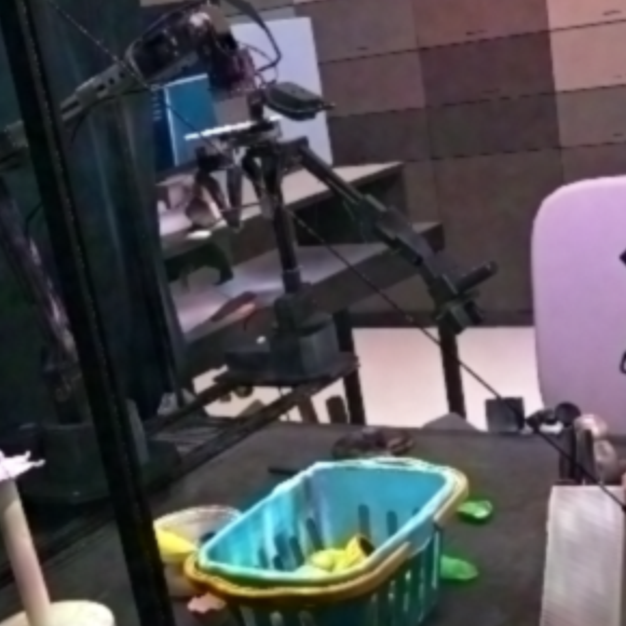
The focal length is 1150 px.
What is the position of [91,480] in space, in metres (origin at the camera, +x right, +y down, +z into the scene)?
(-0.280, 0.213, 1.472)

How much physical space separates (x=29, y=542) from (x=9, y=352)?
551 mm

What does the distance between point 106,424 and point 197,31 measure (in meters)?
0.592

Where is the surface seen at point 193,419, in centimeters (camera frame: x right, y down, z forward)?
(-19.1, 17.2, 185.0)

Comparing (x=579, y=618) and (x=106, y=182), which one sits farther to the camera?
(x=106, y=182)

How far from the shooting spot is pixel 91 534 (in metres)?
1.454

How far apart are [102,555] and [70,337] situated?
29.1 cm

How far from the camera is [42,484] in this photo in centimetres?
150.3

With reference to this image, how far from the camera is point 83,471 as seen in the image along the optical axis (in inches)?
57.78

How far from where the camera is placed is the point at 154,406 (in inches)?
74.22

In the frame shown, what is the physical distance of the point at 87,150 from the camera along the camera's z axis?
1.736 m

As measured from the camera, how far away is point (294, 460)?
5.219ft

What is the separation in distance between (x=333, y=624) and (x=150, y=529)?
0.179m

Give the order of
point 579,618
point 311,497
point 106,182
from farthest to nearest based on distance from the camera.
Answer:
point 106,182
point 311,497
point 579,618

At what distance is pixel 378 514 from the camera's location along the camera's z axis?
115.3cm

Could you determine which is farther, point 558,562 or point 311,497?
point 311,497

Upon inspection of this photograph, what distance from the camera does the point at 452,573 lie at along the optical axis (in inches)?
45.80
